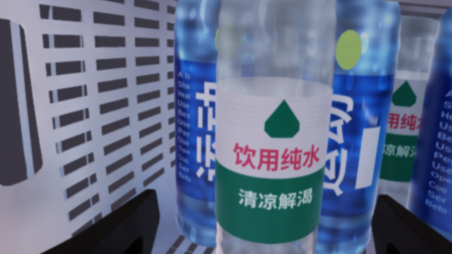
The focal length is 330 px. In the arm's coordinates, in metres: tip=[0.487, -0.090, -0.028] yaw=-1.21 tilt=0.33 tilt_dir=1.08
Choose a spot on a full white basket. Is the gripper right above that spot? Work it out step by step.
Full white basket: pixel (35, 231)
Spot straight below the gripper: (287, 158)
Gap right in the image ≈ -0.136 m
Gap up in the image ≈ -0.057 m
Image right, in the arm's axes = (cos(yaw), sin(yaw)) = (cos(-1.21), sin(-1.21)) = (0.353, -0.936)
Image up, in the arm's axes = (-sin(yaw), cos(yaw)) = (0.936, 0.353)
Move = gap right * image right + gap up * image up = -0.136 * (0.353, -0.936) + (-0.057) * (0.936, 0.353) = (-0.101, 0.107) m
Goal = tip + move = (0.487, -0.090) + (-0.101, 0.107) = (0.386, 0.017) m
Distance to move = sqrt((-0.101)^2 + 0.107^2) = 0.147 m
Lined up (within 0.02 m)? 0.147 >= 0.02, so no
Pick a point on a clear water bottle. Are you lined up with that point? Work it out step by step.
Clear water bottle: pixel (267, 17)
Spot straight below the gripper: (287, 158)
Gap right in the image ≈ -0.013 m
Gap up in the image ≈ 0.064 m
Image right, in the arm's axes = (cos(yaw), sin(yaw)) = (cos(-1.21), sin(-1.21)) = (0.353, -0.936)
Image up, in the arm's axes = (-sin(yaw), cos(yaw)) = (0.936, 0.353)
Move = gap right * image right + gap up * image up = -0.013 * (0.353, -0.936) + 0.064 * (0.936, 0.353) = (0.055, 0.035) m
Goal = tip + move = (0.487, -0.090) + (0.055, 0.035) = (0.542, -0.055) m
Distance to move = sqrt(0.055^2 + 0.035^2) = 0.065 m
Lined up (within 0.02 m)? 0.065 >= 0.02, so no
